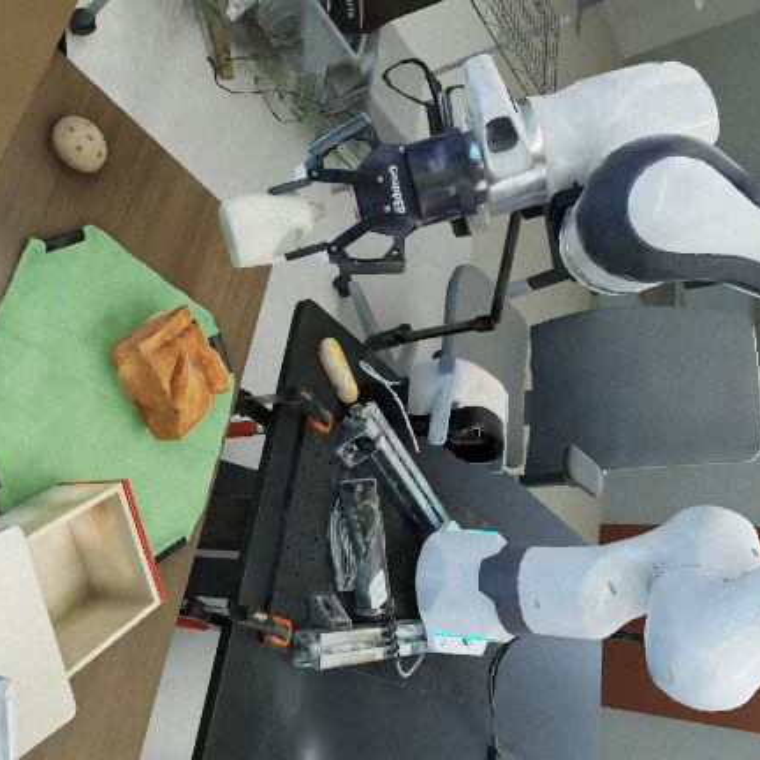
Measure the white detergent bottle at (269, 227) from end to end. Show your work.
Physical span ≈ 8.9 cm
Edge pixels: (223, 233), (318, 221)
Span in pixels = √((318 - 223)² + (233 - 221)²) = 96 px
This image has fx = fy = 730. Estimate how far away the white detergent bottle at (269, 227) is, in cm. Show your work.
Depth = focal length · physical span / span in pixels = 730 · 8.9 / 96 = 67.7 cm
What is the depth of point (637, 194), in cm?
48.1
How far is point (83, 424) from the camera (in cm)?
69.7
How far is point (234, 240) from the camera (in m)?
0.636
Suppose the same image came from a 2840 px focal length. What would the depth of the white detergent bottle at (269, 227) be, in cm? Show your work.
Depth = focal length · physical span / span in pixels = 2840 · 8.9 / 96 = 263.3 cm
